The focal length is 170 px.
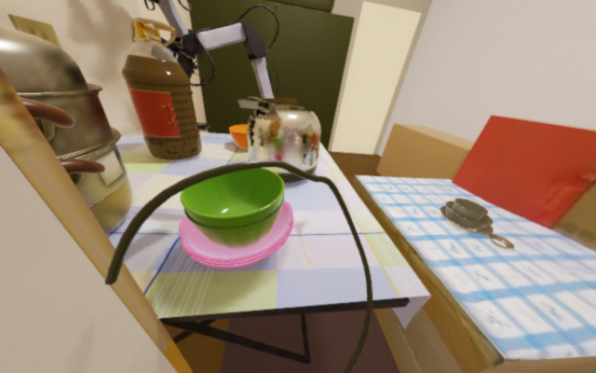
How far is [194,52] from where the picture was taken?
646 mm

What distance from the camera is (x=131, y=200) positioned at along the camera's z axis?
345 mm

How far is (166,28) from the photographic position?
1.470 feet

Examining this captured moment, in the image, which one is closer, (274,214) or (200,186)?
(274,214)

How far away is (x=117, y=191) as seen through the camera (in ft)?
0.978

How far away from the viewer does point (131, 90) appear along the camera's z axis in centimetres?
46.2

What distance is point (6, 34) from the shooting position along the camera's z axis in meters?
0.181

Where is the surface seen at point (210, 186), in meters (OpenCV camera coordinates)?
(-0.155, -0.001, 0.310)

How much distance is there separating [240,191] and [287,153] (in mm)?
172

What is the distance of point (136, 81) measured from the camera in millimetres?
446

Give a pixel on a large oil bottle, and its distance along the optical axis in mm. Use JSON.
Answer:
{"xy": [146, 87], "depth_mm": 453}

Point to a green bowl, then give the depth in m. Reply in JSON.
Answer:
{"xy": [245, 236], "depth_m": 0.236}

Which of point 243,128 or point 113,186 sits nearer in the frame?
point 113,186

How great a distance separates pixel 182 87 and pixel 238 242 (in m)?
0.512

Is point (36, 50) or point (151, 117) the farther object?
point (151, 117)

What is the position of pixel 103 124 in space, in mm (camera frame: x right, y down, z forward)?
(-307, -98, 275)

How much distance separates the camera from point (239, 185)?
0.341 meters

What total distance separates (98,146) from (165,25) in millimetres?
404

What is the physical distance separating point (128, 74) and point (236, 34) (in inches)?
17.69
